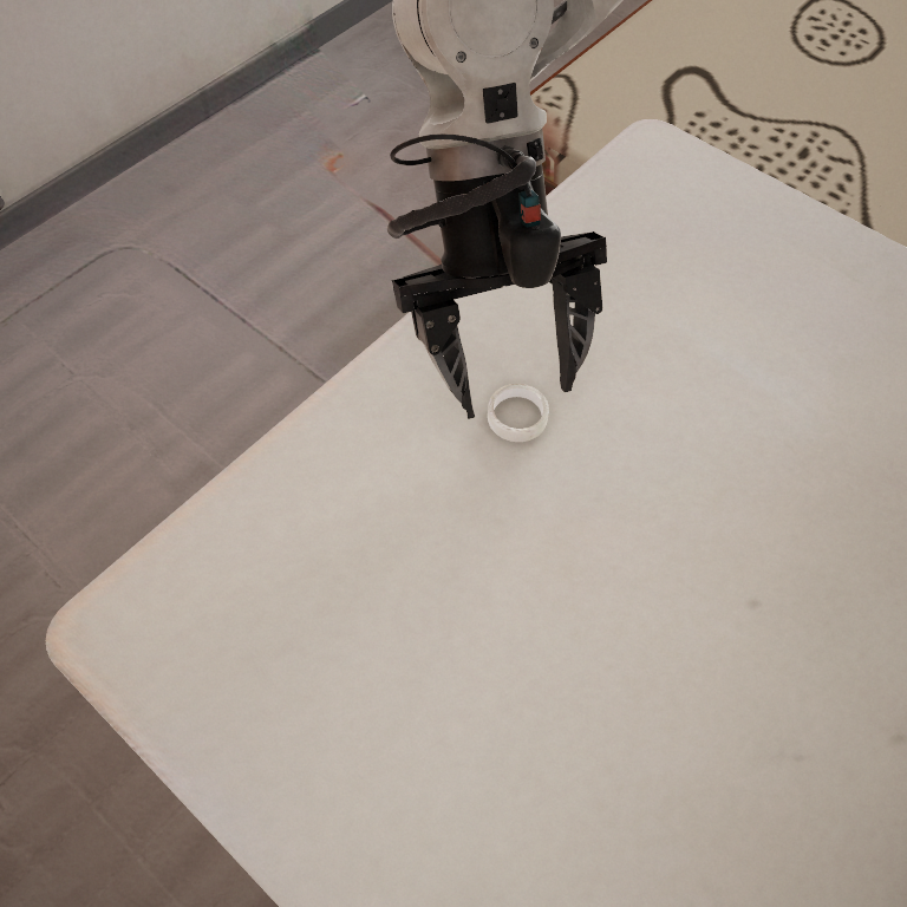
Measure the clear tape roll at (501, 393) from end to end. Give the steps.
True size ≈ 4.5 cm
Endpoints: (488, 412), (549, 412)
Size in pixels = 549 - 488 = 61 px
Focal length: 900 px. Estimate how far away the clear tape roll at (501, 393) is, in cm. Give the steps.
Depth = focal length · true size / size in pixels = 900 · 4.5 / 61 = 66.4 cm
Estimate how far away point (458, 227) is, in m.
0.568
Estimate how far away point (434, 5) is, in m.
0.484
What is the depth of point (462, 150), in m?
0.540
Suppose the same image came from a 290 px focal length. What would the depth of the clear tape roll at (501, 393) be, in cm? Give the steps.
Depth = focal length · true size / size in pixels = 290 · 4.5 / 61 = 21.4 cm
